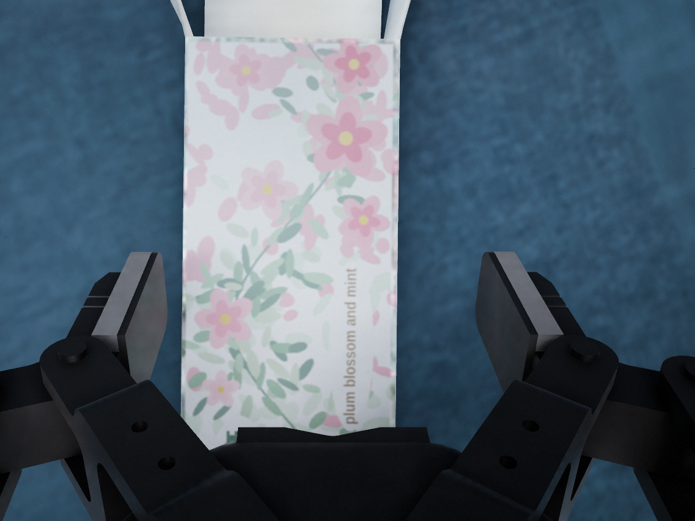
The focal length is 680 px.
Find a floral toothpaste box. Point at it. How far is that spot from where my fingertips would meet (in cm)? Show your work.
Where the fingertips would meet: at (321, 276), depth ≈ 17.5 cm
Floral toothpaste box: at (293, 281), depth ≈ 18.3 cm
Forward = object depth − fingertip depth = 18.3 − 17.5 = 0.8 cm
Right of the fingertips ≈ -0.7 cm
Down from the fingertips ≈ 0.2 cm
Total distance = √(forward² + right² + down²) = √(0.8² + (-0.7)² + 0.2²) = 1.1 cm
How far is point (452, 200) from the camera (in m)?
0.227
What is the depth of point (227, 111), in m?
0.183
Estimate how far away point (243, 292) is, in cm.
18.3
